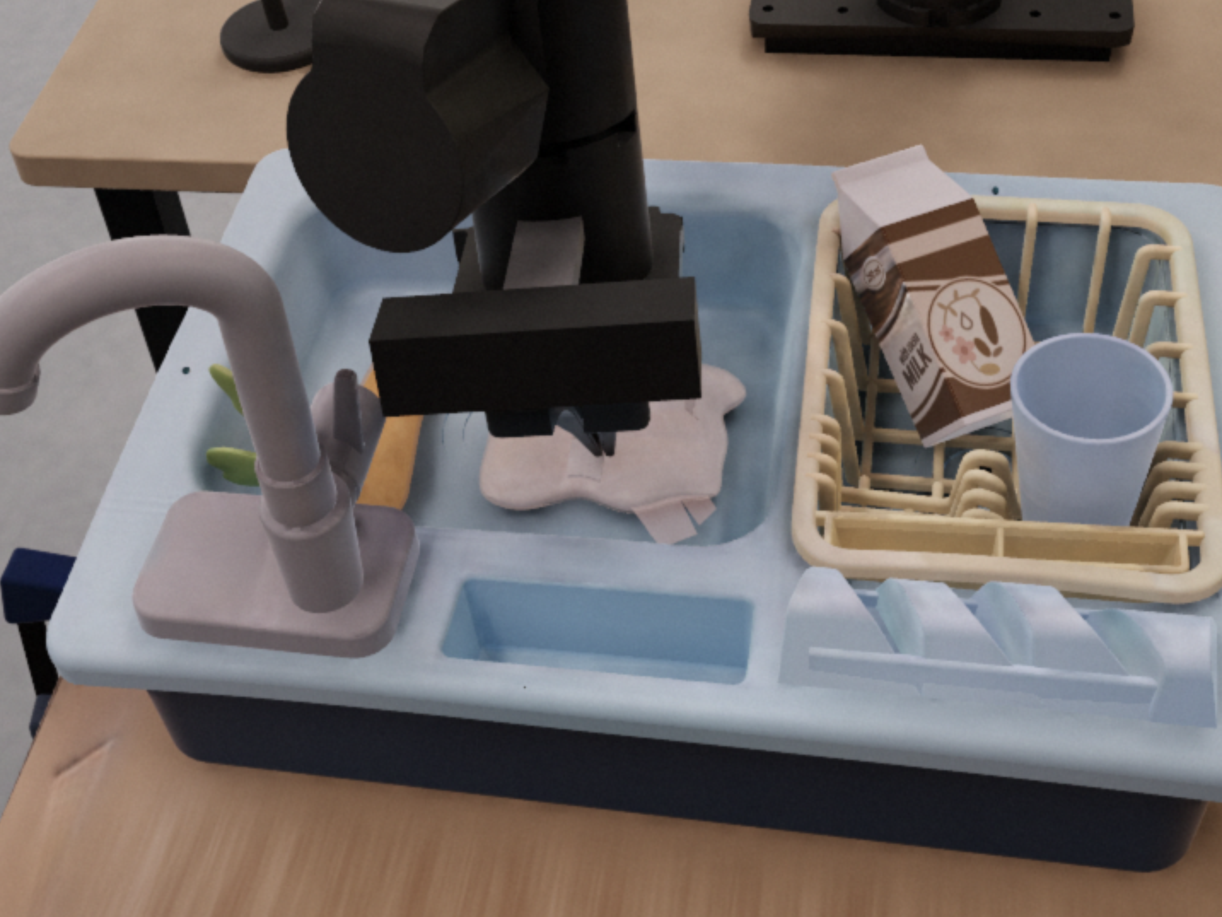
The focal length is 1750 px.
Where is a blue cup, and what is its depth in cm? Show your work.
Position in the image: (1077, 477)
Edges: (1014, 429), (1161, 429)
Span in the image = 1161 - 1014 = 147 px
Physical span ~ 4.4 cm
Depth = focal length * physical span / span in the image = 1750 * 4.4 / 147 = 52.4 cm
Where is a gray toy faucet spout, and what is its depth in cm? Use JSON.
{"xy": [260, 340], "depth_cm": 47.0}
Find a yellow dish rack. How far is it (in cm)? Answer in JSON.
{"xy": [1139, 562], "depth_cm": 55.9}
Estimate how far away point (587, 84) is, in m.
0.518
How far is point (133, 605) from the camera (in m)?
0.557
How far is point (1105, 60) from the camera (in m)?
0.917
